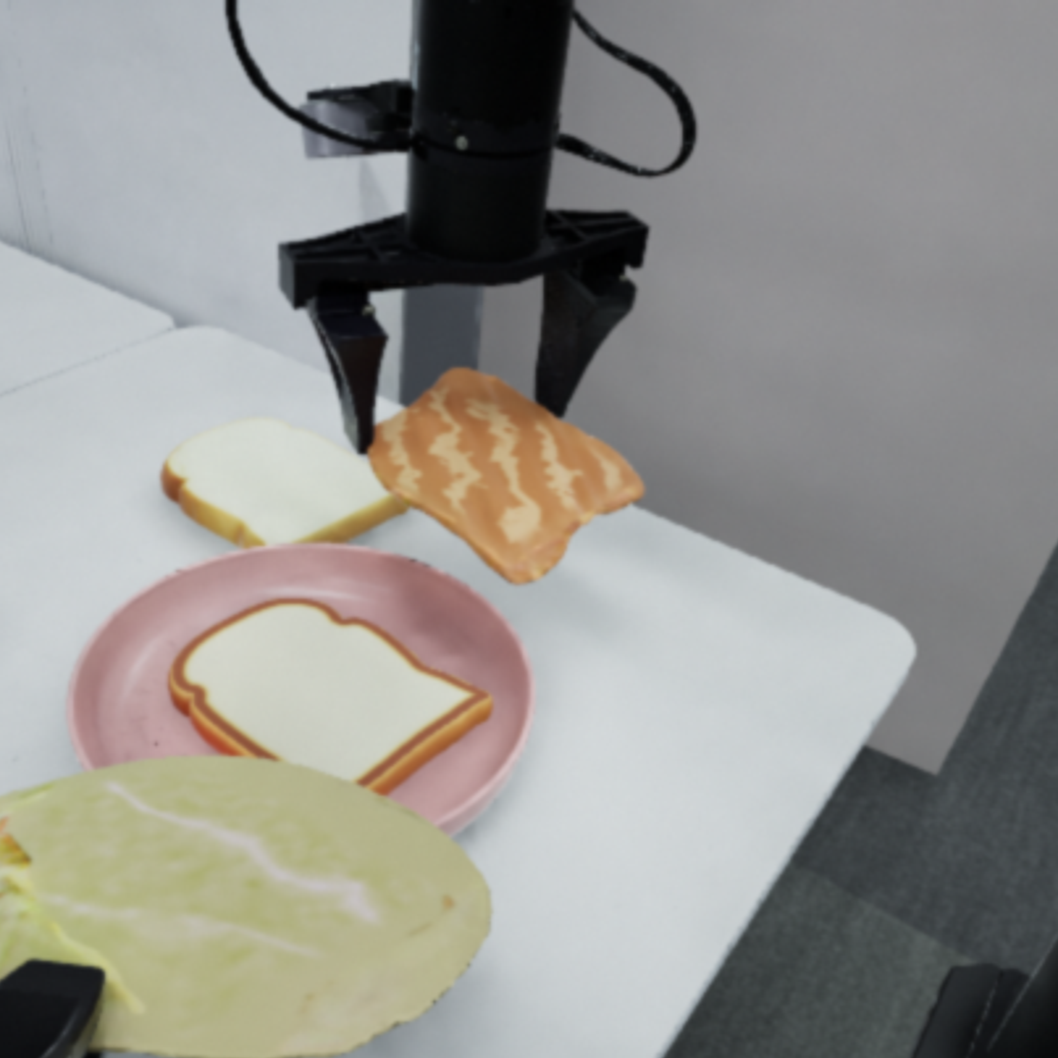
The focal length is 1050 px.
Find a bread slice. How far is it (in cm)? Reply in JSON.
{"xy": [368, 678], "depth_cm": 50.2}
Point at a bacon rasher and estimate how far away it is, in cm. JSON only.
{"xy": [510, 507], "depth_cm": 44.4}
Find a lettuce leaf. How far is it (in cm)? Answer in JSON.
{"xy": [360, 914], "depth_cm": 30.6}
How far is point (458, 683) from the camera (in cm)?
50.5
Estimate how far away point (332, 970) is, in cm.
28.2
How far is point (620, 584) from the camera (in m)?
0.611
